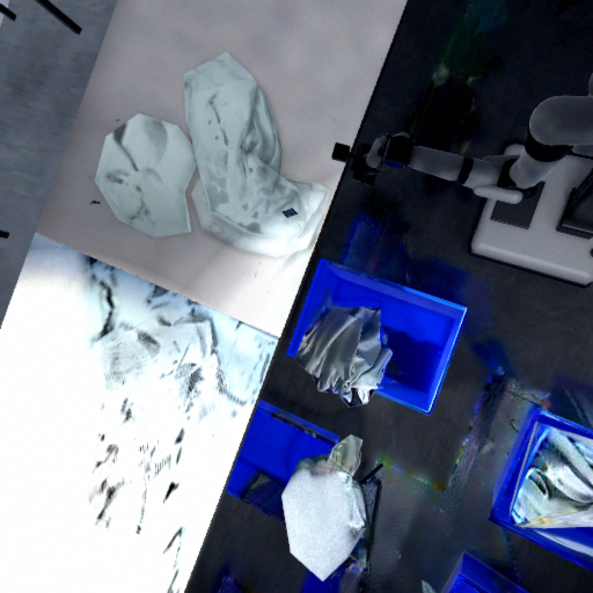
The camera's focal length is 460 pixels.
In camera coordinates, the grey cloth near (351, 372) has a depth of 1.84 meters.
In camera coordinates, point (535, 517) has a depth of 1.66 meters.
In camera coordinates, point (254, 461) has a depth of 2.31 meters.
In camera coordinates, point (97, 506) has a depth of 1.63 meters.
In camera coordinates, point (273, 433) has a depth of 2.29 meters.
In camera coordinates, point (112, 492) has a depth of 1.62 meters.
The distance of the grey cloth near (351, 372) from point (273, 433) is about 0.67 meters.
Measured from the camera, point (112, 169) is 1.81 meters away.
